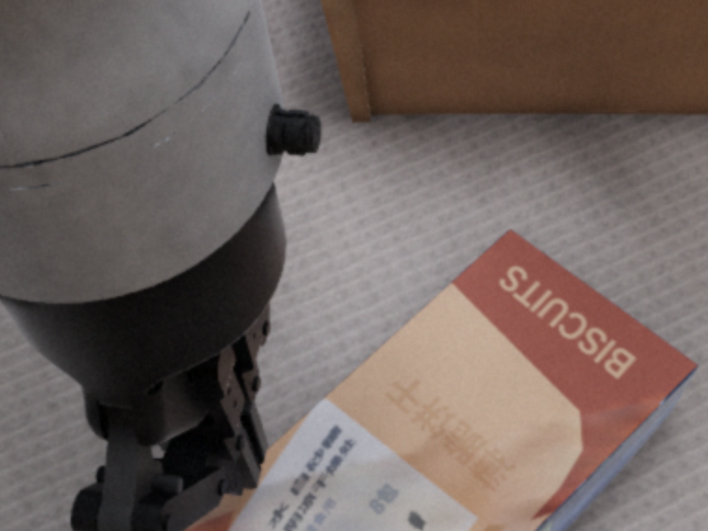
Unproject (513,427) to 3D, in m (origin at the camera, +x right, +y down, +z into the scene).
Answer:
(0.061, 0.062, 0.439)

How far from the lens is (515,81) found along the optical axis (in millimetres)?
547

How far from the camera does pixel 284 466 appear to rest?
0.44 meters

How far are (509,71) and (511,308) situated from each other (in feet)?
0.44

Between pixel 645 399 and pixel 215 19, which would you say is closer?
pixel 215 19

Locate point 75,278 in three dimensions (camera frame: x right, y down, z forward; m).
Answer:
(-0.057, 0.003, 0.236)

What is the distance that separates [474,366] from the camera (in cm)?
45.2

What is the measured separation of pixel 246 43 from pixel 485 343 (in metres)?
0.25

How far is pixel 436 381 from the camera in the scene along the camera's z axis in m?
0.45

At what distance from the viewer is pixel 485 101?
0.56 metres

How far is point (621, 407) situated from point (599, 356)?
0.88 inches

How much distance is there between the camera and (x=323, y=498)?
432mm

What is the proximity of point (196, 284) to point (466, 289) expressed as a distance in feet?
0.73

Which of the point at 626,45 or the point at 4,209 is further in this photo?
the point at 626,45

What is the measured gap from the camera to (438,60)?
0.54 metres

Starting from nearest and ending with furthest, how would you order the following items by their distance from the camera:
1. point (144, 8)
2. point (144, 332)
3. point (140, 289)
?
point (144, 8), point (140, 289), point (144, 332)

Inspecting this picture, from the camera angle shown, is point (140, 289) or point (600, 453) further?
point (600, 453)

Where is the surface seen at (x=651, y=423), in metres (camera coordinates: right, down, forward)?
(0.118, 0.063, 0.453)

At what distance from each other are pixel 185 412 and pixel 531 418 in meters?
0.17

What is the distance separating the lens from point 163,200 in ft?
0.74

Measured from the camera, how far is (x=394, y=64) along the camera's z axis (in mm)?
538

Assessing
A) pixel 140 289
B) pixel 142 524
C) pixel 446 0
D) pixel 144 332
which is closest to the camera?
pixel 140 289

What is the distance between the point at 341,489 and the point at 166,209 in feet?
0.75
